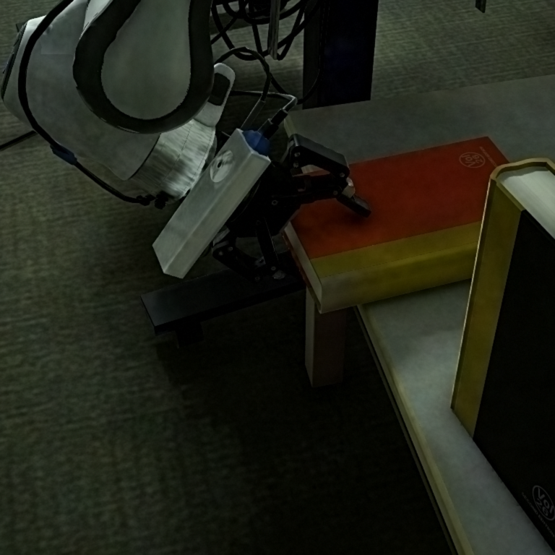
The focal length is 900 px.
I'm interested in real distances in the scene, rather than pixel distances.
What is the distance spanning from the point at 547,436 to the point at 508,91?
59.5 cm

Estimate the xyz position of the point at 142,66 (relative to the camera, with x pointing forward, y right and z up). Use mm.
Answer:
(624, -94, 146)

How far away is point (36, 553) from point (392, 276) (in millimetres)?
635

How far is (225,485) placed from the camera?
1.218 metres

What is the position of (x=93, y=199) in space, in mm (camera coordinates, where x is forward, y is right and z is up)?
(1659, -338, 143)

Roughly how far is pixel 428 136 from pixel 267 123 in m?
0.367

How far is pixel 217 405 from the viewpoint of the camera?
4.316ft

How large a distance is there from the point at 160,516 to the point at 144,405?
0.617ft

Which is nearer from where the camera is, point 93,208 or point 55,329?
point 55,329

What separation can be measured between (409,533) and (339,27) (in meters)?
0.650

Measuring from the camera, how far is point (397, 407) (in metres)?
1.077

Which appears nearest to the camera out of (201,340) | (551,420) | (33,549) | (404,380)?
(551,420)

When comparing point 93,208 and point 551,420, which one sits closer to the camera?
point 551,420

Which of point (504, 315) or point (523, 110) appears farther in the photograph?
point (523, 110)

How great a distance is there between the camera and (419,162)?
925 mm

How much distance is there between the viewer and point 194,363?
1373 millimetres

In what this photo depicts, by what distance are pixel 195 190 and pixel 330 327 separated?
541mm

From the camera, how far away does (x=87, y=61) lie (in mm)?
630

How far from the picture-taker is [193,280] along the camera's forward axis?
1403mm

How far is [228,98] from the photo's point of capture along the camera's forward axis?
1.895m

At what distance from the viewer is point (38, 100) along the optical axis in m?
0.720

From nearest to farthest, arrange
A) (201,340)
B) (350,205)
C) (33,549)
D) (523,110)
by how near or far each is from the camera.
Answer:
(350,205), (523,110), (33,549), (201,340)

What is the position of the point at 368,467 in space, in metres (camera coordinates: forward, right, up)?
(1.235, 0.125, -0.261)
